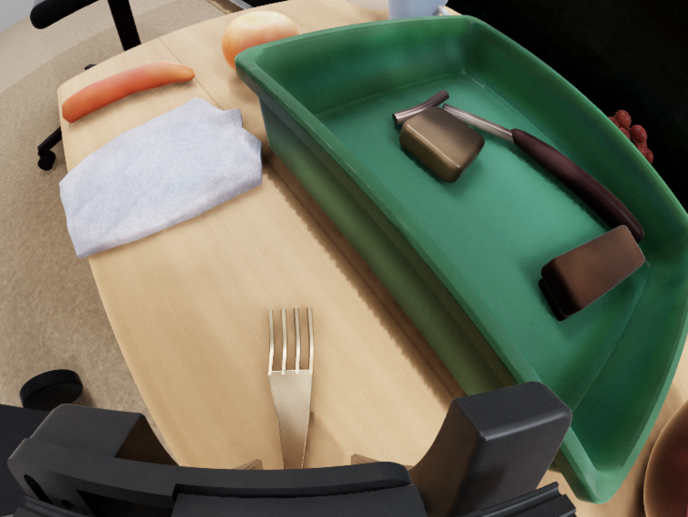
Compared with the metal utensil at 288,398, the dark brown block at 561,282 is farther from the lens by 29 mm.
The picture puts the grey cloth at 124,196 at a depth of 192 mm.
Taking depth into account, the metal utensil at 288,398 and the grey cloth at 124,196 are 171 mm apart.
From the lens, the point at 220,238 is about 194 mm away.
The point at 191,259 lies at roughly 185 mm from the camera.
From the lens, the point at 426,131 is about 226 mm away.
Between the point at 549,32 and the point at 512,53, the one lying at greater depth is the point at 549,32.
